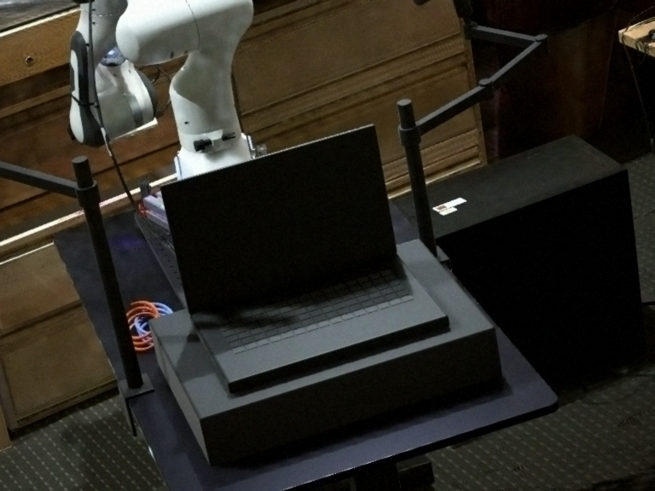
How far would I have to move to get from point [602, 393] to the open laptop computer located at [298, 270] in a straight line?
a) 257 cm
b) 135 cm
c) 71 cm
b

How far off is point [649, 323] from whoever took this picture?
a) 2006 cm
b) 4103 cm
c) 480 cm
d) 981 cm
c

What depth does the camera see the open laptop computer located at [298, 270] at?
a) 572 cm
b) 342 cm
b

Give the depth of point [445, 216] relative to the camera.
a) 442 cm
b) 220 cm
c) 55 cm
d) 110 cm
a

What's the z-distance of point [602, 393] from the camera?
a) 457 cm
b) 233 cm
a

